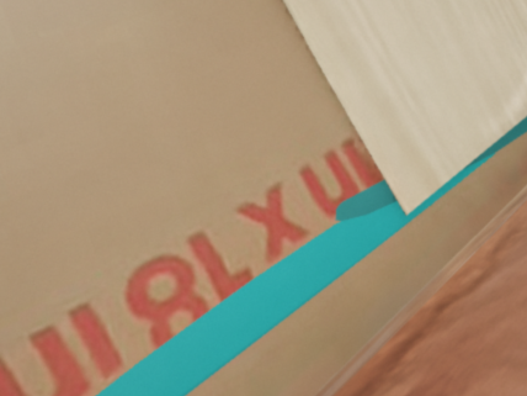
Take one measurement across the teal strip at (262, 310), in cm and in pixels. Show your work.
Real size ≈ 1.9 cm
Edges: (243, 285), (275, 326)
Size in the image = sqrt((275 - 243)^2 + (326 - 285)^2) = 52 px
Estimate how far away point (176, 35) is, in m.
0.181
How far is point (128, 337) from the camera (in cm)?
15.2
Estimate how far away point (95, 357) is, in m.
0.146
